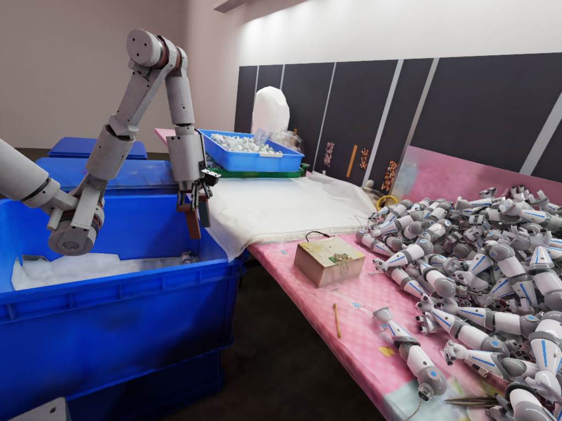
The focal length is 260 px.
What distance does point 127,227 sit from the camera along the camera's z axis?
0.942m

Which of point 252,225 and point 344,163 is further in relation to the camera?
point 344,163

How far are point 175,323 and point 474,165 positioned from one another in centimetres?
93.2

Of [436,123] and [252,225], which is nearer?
[252,225]

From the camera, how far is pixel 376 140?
1.049 meters

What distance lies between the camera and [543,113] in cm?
63.9

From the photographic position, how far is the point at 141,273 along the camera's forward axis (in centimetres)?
56.0

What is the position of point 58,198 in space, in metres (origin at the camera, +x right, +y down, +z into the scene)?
(-0.398, -0.022, 0.462)

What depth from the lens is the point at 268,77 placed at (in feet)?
5.637

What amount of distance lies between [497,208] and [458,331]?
31.6cm

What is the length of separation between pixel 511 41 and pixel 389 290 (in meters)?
0.740

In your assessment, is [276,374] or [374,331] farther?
[276,374]

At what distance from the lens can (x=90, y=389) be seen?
2.045ft

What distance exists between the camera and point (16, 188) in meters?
0.409

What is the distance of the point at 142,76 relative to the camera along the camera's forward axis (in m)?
0.422

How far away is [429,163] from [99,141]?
91.7cm

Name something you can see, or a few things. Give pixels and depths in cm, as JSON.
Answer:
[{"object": "metal box", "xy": [344, 262], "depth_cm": 53.2}]

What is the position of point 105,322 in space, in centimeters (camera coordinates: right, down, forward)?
(-39.0, 24.9, 57.2)
